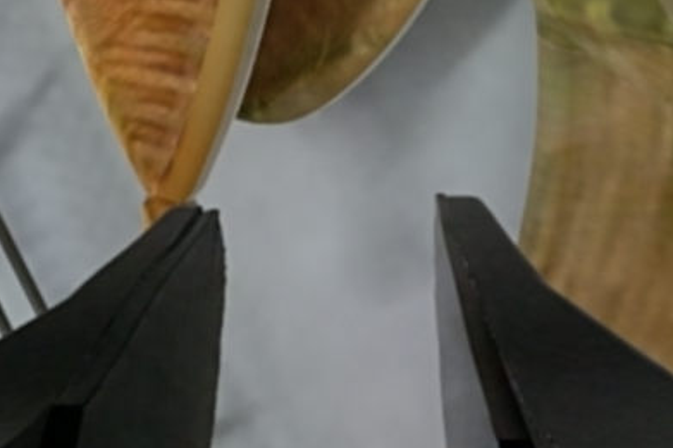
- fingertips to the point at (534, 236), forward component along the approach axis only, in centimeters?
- 2.9 cm ahead.
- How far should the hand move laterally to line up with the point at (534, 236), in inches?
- 1.3 in right to line up with the point at (534, 236).
